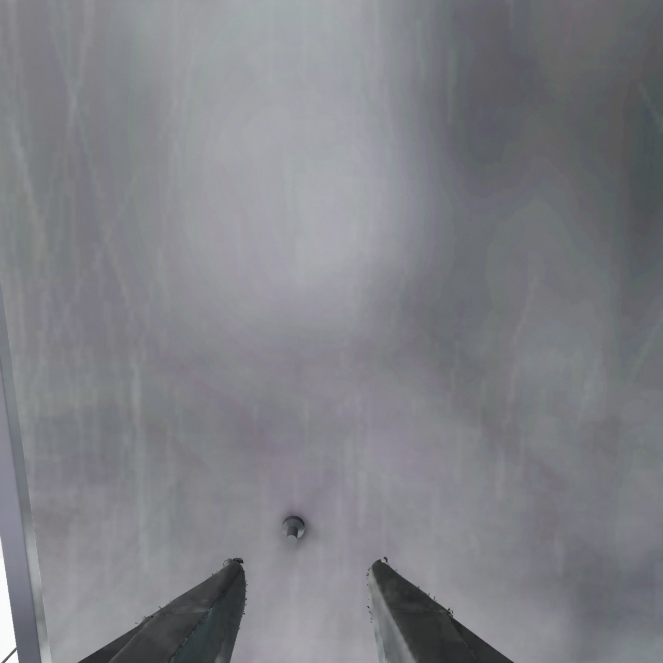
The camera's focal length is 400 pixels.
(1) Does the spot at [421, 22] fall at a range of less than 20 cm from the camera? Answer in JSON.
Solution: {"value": true}
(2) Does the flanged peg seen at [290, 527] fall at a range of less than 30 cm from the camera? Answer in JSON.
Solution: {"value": true}
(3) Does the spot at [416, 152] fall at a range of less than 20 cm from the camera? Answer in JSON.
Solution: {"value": true}
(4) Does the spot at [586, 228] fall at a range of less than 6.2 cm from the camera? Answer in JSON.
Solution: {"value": false}
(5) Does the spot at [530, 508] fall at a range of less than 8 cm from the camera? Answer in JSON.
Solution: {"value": false}
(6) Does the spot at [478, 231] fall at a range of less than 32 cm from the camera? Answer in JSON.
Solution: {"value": true}
